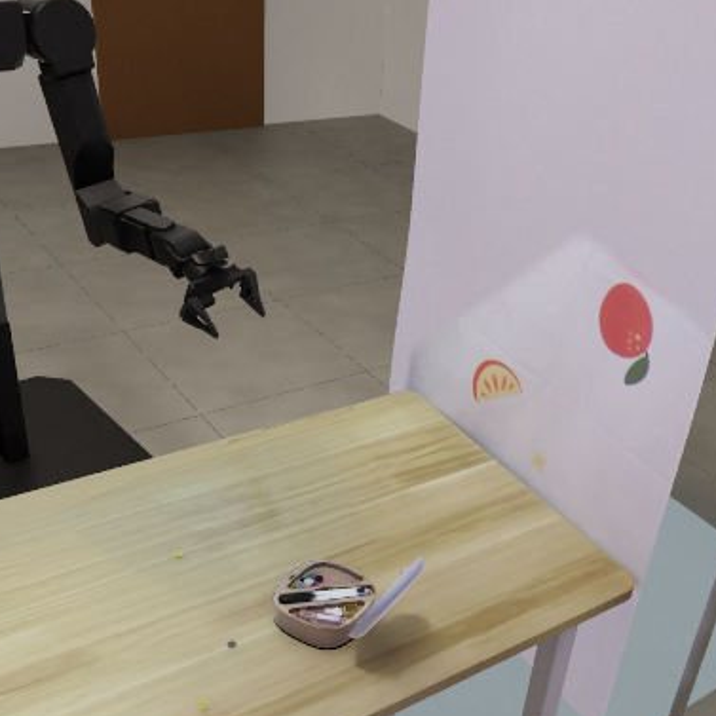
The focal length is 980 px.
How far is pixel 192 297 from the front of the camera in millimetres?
1833

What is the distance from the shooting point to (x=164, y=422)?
297.8cm

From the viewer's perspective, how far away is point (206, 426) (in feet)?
9.753

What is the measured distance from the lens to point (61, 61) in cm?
188.8

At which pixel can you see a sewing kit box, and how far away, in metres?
(295, 629), 1.205 metres

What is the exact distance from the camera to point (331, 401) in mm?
3138

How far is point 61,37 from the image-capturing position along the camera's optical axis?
6.149 feet

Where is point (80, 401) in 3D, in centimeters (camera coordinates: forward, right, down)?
(257.6, -70.0, 11.9)

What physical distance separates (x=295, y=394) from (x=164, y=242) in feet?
4.481

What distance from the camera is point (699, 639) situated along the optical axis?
1.401 meters

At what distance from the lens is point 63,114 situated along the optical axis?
1948 mm

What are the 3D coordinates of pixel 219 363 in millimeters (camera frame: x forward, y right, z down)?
(3307, -451, 27)
